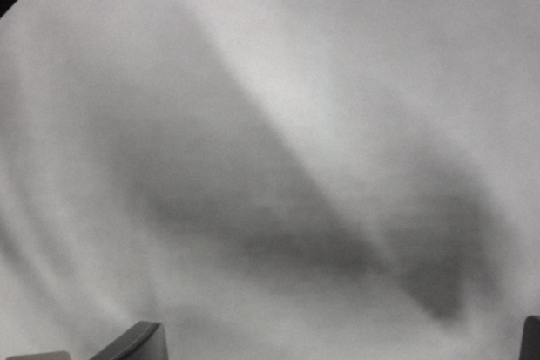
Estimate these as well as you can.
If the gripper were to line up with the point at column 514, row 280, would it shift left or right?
Right

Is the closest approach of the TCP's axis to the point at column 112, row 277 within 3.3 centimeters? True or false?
False

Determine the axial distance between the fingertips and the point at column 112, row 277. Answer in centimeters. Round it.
1 centimeter

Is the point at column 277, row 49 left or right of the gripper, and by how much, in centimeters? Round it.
Left: 2 centimeters

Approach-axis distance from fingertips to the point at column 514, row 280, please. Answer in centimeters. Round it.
2 centimeters

